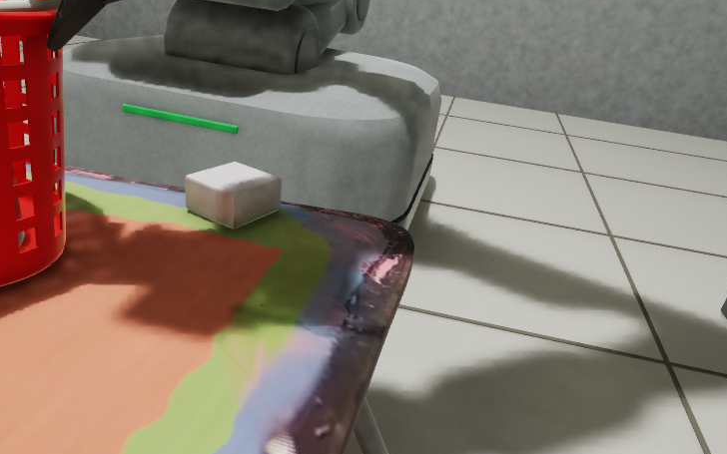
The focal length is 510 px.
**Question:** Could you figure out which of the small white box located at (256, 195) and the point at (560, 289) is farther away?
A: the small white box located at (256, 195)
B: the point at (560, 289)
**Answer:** B

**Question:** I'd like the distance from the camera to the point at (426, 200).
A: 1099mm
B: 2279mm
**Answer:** A

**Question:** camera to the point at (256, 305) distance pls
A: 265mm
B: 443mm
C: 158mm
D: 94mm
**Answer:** A

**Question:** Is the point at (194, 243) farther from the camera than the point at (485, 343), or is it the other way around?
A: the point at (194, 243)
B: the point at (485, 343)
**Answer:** B

